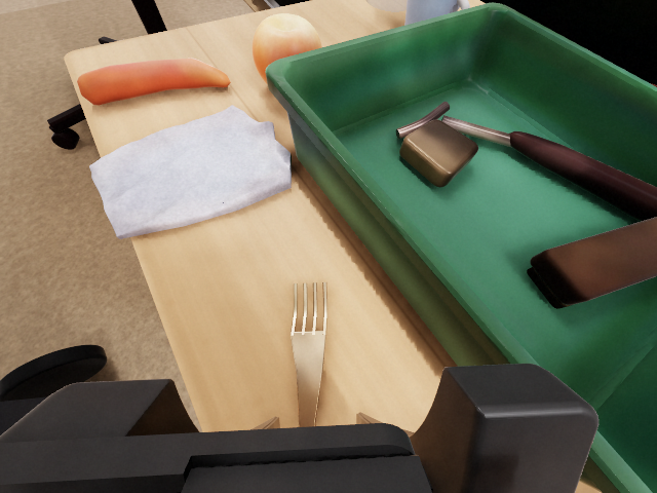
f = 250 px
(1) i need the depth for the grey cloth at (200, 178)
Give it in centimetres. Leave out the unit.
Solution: 21.1
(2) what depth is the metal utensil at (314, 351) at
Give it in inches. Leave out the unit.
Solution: 6.2
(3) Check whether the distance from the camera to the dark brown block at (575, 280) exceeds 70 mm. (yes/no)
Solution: Yes
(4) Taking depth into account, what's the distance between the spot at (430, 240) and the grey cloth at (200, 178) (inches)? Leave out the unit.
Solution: 7.7
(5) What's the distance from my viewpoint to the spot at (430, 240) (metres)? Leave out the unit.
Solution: 0.201
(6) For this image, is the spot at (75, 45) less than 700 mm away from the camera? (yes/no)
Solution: No
